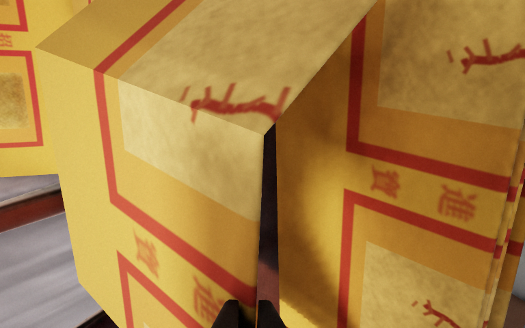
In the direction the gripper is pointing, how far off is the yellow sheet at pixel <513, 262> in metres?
0.054
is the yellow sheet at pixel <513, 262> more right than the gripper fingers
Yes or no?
yes
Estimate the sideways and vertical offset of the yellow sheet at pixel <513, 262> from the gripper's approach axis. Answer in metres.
right by 0.112, down by 0.026
